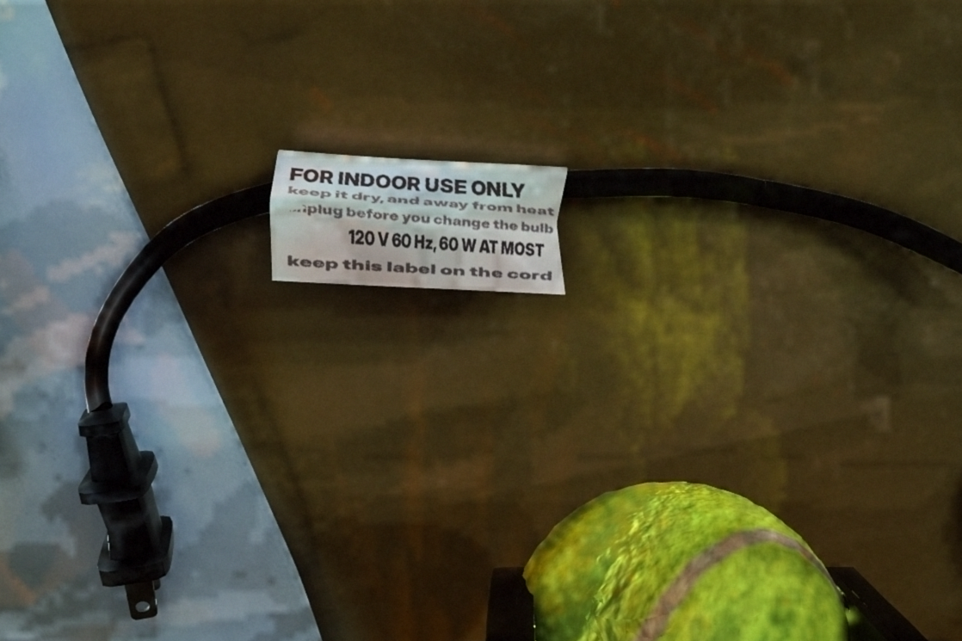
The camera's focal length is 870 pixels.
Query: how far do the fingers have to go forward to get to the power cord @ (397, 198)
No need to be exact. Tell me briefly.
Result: Looks like 4 cm.
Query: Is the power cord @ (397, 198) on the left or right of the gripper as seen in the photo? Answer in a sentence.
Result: That's left.
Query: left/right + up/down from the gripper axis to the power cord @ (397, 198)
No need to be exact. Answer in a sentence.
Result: Move the gripper 5 cm left and 8 cm up.
